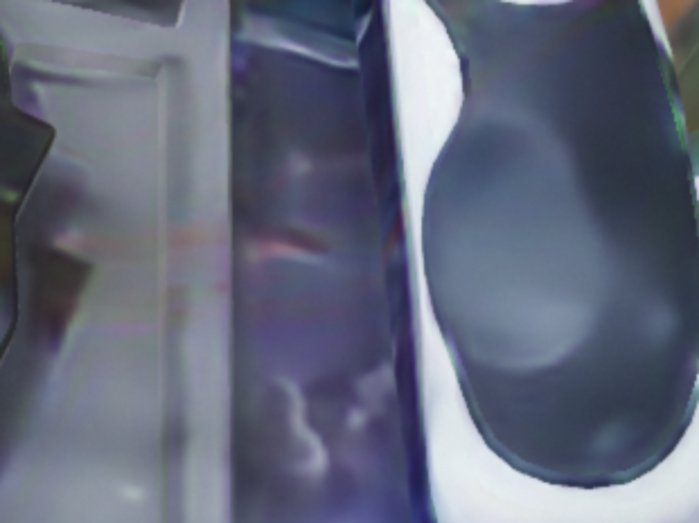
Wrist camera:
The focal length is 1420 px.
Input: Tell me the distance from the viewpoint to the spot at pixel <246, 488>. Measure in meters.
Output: 0.147 meters
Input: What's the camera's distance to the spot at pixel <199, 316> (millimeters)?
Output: 153 millimeters
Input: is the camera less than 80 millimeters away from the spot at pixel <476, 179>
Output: no
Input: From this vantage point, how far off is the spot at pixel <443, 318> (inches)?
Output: 5.5 inches
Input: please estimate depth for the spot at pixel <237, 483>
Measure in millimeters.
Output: 147 millimeters
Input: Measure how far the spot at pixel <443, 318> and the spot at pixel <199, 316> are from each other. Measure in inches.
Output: 1.1 inches
